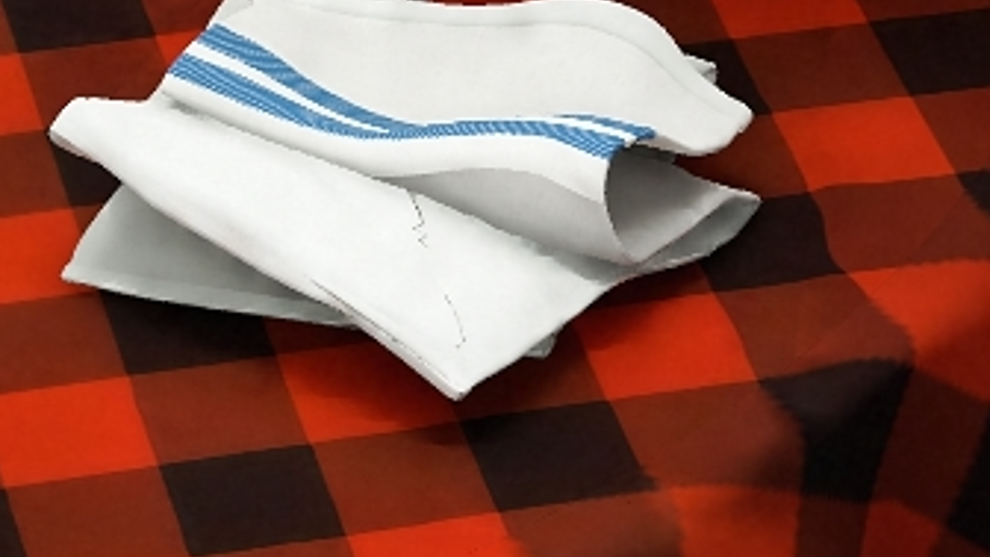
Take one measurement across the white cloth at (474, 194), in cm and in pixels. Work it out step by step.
True span ≈ 18.4 cm
Edges: (91, 161), (749, 218)
Span in pixels = √((749 - 91)² + (218 - 161)²) = 660 px
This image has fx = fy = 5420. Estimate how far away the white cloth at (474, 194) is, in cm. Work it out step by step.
Distance = focal length × true span / span in pixels = 5420 × 18.4 / 660 = 151.1 cm
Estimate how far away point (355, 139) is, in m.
1.45
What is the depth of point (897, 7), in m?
1.58
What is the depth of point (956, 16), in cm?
157.2
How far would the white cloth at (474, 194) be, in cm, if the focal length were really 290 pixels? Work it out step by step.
Distance = focal length × true span / span in pixels = 290 × 18.4 / 660 = 8.1 cm
